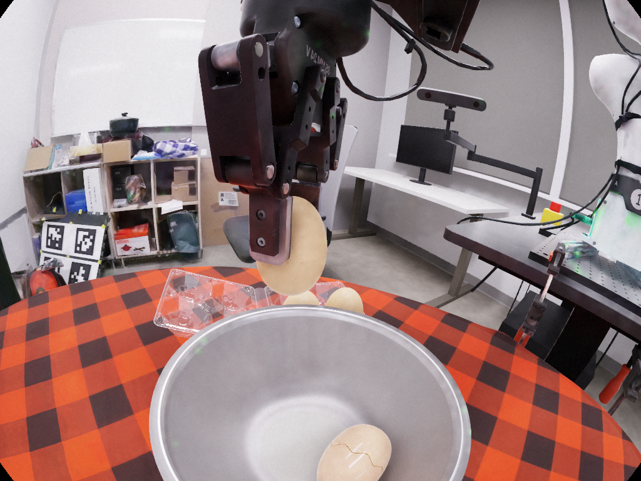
Estimate the true distance between point (563, 280) and point (289, 6). -> Approx. 0.431 m
Guess how far point (557, 189) is from the lens. -> Approx. 1.283 m
Camera-wise, point (36, 285) or point (563, 280), which is closer? -> Point (563, 280)
Say whether point (289, 6) is located less than 0.2 m from the camera that shot this. Reply YES or NO. -> YES
Could you work out the distance between point (419, 397) and point (46, 331)? -> Approx. 0.418 m
hey which is further back, point (419, 397) or point (282, 117) -> Point (419, 397)
Compute the depth of point (46, 331) in camera coordinates. -> Approx. 0.195 m
Distance, point (36, 285) to point (282, 117)? -> Approx. 1.692 m
